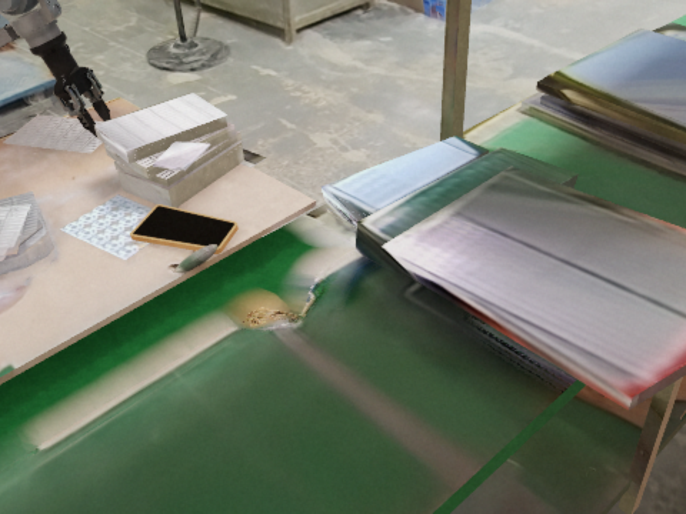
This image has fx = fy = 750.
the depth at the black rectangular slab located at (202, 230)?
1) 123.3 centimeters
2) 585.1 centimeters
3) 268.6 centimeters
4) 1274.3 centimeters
1

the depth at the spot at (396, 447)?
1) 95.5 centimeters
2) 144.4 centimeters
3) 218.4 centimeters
1

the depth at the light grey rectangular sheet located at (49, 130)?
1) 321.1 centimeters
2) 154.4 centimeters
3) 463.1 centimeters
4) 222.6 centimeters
2

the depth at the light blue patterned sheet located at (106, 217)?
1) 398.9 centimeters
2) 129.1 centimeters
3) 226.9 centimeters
2

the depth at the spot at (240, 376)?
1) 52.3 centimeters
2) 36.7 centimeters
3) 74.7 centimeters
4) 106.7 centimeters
4

